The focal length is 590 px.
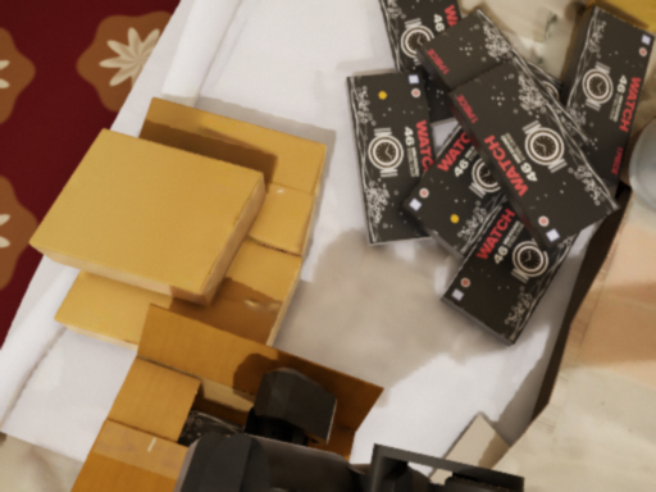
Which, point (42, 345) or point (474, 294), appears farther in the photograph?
point (474, 294)

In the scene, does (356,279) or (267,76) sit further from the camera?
(267,76)

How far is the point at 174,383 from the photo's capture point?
0.476m

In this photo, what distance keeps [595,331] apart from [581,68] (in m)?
0.285

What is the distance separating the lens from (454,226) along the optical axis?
594 millimetres

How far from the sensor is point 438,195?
23.47 inches

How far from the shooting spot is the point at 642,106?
678 mm

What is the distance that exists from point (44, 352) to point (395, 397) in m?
0.337

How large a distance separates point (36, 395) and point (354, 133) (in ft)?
1.309

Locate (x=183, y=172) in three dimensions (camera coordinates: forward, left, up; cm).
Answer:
(50.8, 12.4, 6.4)

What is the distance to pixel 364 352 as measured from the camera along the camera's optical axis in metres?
0.581

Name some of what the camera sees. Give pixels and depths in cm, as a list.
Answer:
- watch box (501,95): 58.1 cm
- sealed carton (195,224): 49.4 cm

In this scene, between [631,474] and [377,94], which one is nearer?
[631,474]

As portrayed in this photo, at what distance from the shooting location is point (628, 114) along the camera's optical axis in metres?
0.634

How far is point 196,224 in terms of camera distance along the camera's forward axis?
1.622 feet

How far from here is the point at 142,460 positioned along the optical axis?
43.8cm

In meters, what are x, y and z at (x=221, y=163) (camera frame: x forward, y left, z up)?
(0.513, 0.093, 0.072)

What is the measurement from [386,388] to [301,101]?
0.328 metres
